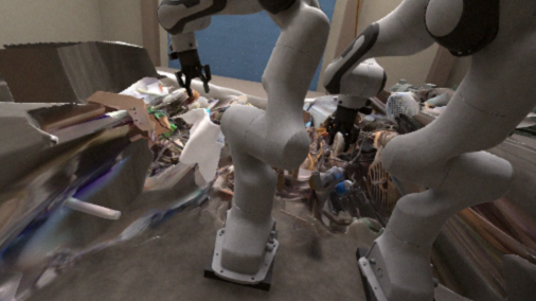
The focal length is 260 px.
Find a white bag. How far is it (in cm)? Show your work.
Pixel: (201, 137)
Endpoints: (193, 109), (208, 182)
Apparent size = sqrt((208 - 193)**2 + (182 - 109)**2) = 75 px
Real size ~ 26.3 cm
Distance = focal length * real size / apparent size = 260 * 26.3 / 75 = 91.2 cm
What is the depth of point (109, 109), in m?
0.848
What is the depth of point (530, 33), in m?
0.369
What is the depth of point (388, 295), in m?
0.637
